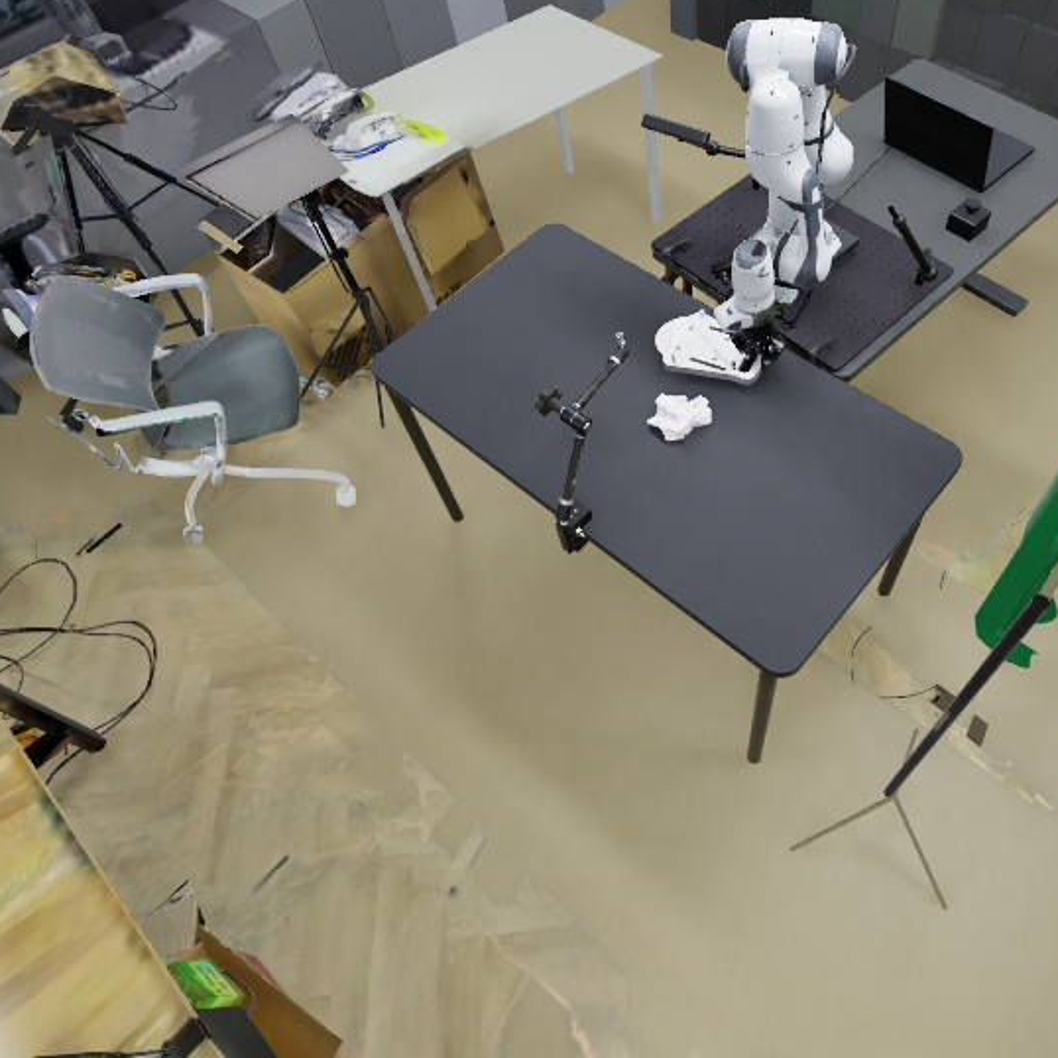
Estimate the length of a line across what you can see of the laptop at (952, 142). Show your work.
True span ≈ 38.8 cm
Opposite edges: (885, 108), (1009, 171)
Span in pixels = √((1009 - 885)² + (171 - 108)²) = 139 px
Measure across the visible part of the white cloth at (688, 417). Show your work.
True span ≈ 13.1 cm
Opposite edges: (655, 416), (711, 419)
Span in pixels = √((711 - 655)² + (419 - 416)²) = 56 px
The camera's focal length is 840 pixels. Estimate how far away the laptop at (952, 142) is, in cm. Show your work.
Distance from the camera = focal length × true span / span in pixels = 840 × 38.8 / 139 = 234.5 cm
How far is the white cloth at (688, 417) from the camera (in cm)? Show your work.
Distance from the camera = focal length × true span / span in pixels = 840 × 13.1 / 56 = 196.5 cm
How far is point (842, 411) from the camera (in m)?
1.95
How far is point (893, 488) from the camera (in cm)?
182.8
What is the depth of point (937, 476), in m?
1.84
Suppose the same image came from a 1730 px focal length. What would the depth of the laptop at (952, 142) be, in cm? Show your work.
Distance from the camera = focal length × true span / span in pixels = 1730 × 38.8 / 139 = 482.9 cm
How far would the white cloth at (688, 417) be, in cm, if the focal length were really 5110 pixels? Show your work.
Distance from the camera = focal length × true span / span in pixels = 5110 × 13.1 / 56 = 1195.4 cm
